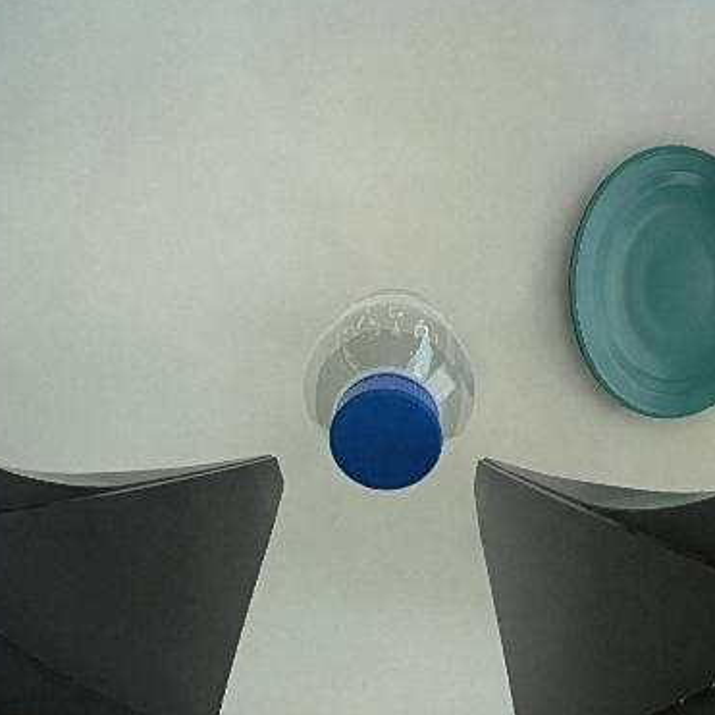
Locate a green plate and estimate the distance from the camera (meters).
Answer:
(675, 353), 0.216 meters

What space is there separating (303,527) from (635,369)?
0.236 m

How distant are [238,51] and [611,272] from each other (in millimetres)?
259

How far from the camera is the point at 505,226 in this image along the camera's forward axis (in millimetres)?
216

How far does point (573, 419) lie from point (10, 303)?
0.417 metres

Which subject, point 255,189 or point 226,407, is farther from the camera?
point 226,407

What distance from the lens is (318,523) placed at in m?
0.272

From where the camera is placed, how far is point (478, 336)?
0.761 ft

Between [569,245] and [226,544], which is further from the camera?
[569,245]

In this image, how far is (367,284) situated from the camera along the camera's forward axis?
0.759 feet

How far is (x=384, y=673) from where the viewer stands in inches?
12.22

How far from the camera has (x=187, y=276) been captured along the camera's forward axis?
0.790 feet

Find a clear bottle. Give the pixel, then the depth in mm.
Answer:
(407, 345), 128 mm

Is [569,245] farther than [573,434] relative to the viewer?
No

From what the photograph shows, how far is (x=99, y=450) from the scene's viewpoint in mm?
280

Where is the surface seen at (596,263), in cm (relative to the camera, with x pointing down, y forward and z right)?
(-5.1, 20.3, 13.0)

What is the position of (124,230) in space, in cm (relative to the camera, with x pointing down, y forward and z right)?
(-7.8, 23.8, -15.1)

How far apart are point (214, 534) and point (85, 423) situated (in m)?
0.272

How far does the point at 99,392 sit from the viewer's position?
26.8 cm
